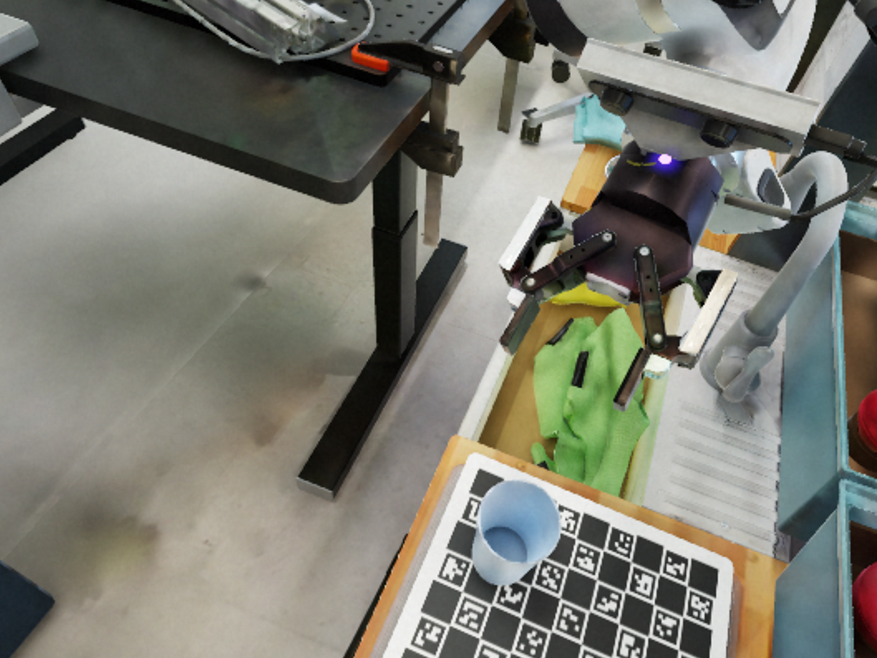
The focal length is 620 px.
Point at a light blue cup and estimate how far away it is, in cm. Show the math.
Location: (521, 527)
Opposite edges: (509, 584), (525, 480)
Apparent span = sqrt((525 - 509)**2 + (584 - 480)**2) = 105 px
Physical span ~ 6.8 cm
Depth = focal length * physical span / apparent span = 620 * 6.8 / 105 = 40.2 cm
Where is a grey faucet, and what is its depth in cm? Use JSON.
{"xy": [789, 274], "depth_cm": 47.6}
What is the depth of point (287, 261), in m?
1.34
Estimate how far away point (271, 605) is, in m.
0.91
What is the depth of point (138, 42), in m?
0.58
